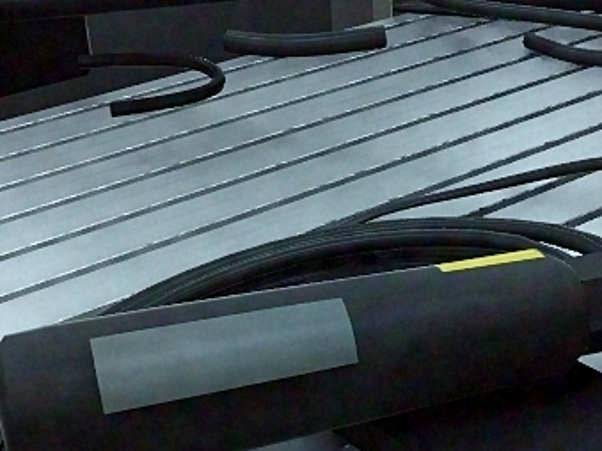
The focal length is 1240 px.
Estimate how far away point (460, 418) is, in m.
0.34
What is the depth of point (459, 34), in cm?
67.8
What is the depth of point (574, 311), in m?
0.33
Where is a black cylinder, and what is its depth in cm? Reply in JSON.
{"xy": [341, 334], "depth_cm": 31.4}
